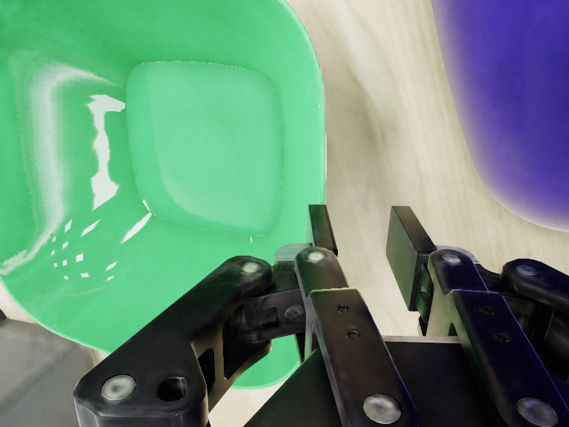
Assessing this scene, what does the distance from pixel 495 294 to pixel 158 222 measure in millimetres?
243

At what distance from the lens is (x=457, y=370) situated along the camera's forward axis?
0.091 metres

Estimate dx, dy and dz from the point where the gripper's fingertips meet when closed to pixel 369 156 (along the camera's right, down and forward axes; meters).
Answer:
(0.019, -0.037, 0.072)

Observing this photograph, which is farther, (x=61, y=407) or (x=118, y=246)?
(x=61, y=407)

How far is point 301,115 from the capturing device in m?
0.218

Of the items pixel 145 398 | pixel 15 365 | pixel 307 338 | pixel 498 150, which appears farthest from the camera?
pixel 15 365

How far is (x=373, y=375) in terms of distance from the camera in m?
0.080

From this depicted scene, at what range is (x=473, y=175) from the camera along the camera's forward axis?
0.756 feet

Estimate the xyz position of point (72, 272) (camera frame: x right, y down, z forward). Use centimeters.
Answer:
(-13.4, 3.7, 28.7)

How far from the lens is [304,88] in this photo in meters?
0.203

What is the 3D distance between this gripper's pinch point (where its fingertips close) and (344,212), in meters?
0.091

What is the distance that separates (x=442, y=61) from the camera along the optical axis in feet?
0.706

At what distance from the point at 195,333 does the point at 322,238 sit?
57 millimetres

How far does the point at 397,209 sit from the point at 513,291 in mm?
52

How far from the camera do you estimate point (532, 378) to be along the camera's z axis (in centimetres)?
8.0

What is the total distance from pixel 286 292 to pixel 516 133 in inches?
4.45

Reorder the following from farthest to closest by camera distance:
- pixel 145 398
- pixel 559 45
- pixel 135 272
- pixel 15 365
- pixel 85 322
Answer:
pixel 15 365 > pixel 135 272 > pixel 85 322 > pixel 559 45 > pixel 145 398

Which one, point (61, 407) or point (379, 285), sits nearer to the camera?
point (379, 285)

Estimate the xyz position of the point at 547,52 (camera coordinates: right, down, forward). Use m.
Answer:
(0.083, -0.051, 0.142)

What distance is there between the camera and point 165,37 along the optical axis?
238 mm

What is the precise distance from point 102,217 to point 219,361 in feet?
0.717

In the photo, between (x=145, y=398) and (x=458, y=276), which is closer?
(x=145, y=398)

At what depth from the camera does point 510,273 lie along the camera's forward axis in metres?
0.121

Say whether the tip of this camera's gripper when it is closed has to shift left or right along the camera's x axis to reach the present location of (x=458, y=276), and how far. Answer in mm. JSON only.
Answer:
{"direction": "right", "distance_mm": 18}

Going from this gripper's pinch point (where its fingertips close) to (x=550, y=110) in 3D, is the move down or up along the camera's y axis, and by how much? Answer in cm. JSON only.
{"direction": "up", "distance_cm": 4.0}

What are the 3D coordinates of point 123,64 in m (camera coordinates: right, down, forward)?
(-0.095, -0.088, 0.266)

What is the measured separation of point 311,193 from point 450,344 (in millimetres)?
126
